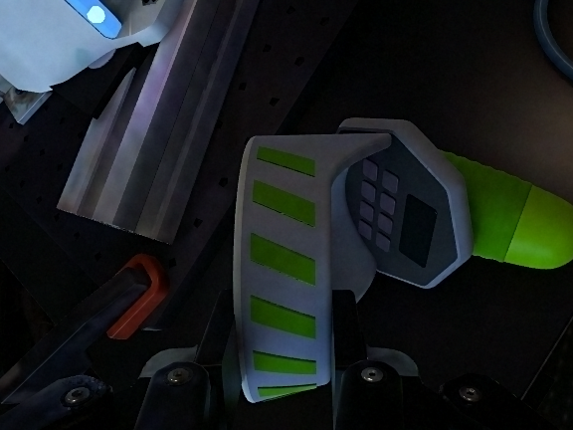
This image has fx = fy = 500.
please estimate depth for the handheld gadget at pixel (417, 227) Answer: 176 mm
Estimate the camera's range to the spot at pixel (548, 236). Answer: 163 mm
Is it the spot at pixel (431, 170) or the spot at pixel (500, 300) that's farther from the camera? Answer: the spot at pixel (500, 300)
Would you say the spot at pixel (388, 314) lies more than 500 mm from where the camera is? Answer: nope
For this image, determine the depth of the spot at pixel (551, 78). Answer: 211 mm
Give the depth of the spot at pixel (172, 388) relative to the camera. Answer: 98 mm
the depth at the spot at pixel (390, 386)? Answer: 95 mm
